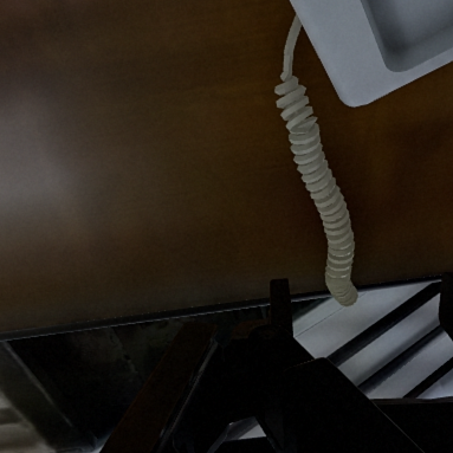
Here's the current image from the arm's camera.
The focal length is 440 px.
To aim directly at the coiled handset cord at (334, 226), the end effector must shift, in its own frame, up.
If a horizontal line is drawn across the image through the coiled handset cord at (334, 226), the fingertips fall below it.
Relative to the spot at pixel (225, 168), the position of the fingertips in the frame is lower.
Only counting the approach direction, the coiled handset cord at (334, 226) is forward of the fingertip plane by 4.0 centimeters.
